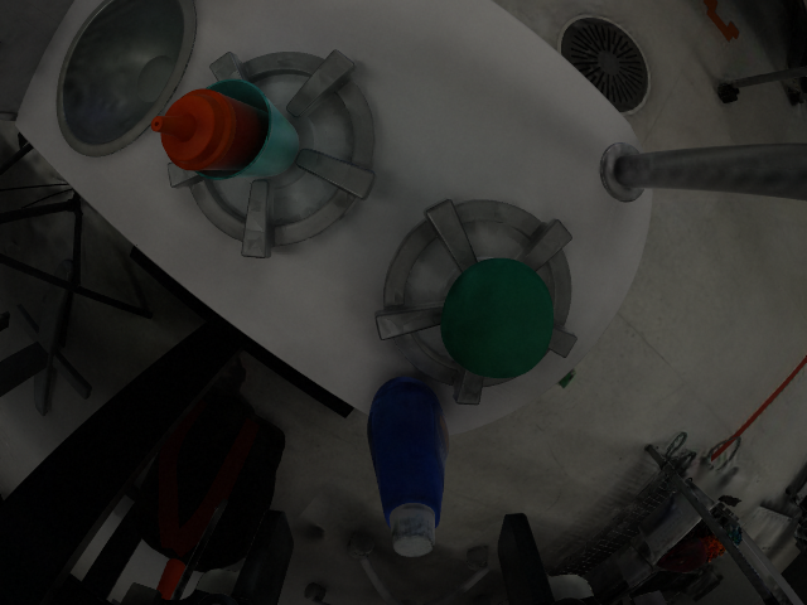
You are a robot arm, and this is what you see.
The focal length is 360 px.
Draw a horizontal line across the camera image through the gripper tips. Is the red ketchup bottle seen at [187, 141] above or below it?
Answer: Above
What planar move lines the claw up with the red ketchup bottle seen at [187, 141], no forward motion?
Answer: Left 81mm; up 134mm
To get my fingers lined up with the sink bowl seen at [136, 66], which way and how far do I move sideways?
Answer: Left 260mm
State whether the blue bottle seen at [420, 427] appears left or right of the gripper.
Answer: Right
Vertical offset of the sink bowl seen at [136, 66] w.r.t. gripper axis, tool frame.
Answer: Up 268mm
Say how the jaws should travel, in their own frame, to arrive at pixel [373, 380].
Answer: Left 20mm; down 18mm; forward 148mm
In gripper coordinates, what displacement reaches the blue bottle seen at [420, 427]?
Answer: Right 12mm; down 18mm; forward 85mm
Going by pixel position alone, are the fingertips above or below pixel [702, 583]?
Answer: Above
